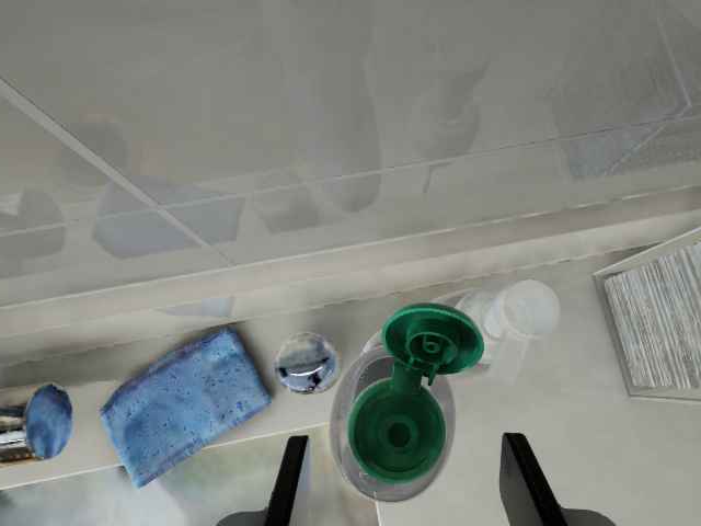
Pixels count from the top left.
> More than 700 mm between the camera and the faucet handle at (x=6, y=419)?
No
> More than 150 mm between the camera and the blue sponge at (x=176, y=424)?
Yes
> More than 70 mm between the camera and point (x=38, y=104)?
Yes
> More than 140 mm between the camera and the clear case at (x=662, y=323)?
Yes
> More than 660 mm between the camera and point (x=552, y=249)?
No
